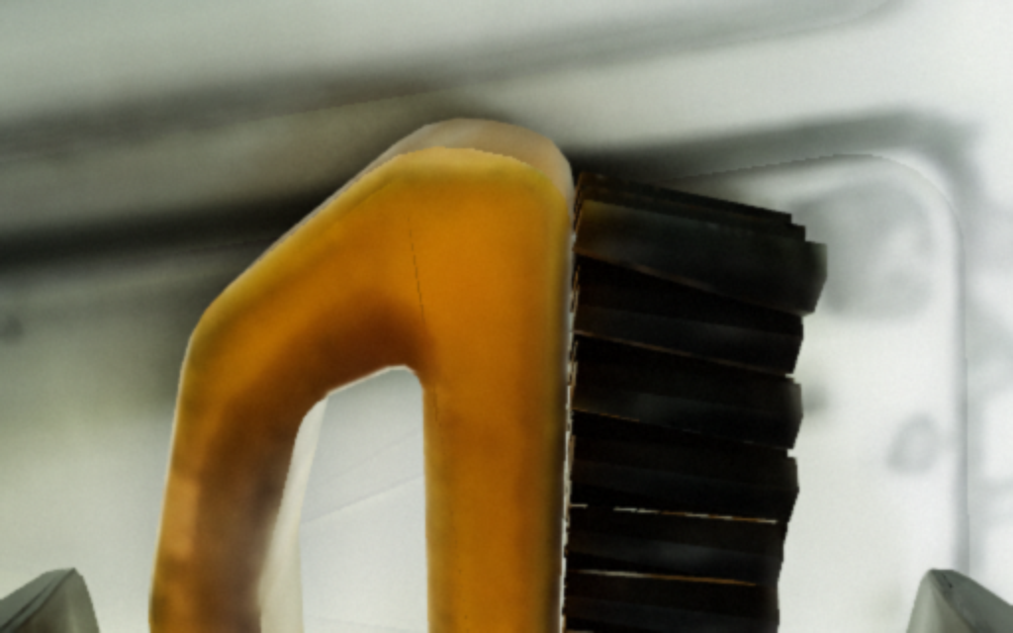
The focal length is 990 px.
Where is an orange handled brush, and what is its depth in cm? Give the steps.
Pixel: (477, 268)
Endpoints: (180, 375), (790, 375)
Size in the image = 790 − 180 = 610 px
True size ≈ 5.5 cm
Distance = focal length × true size / size in the image = 990 × 5.5 / 610 = 8.9 cm
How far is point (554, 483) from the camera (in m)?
0.09
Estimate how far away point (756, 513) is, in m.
0.09
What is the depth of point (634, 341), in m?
0.09
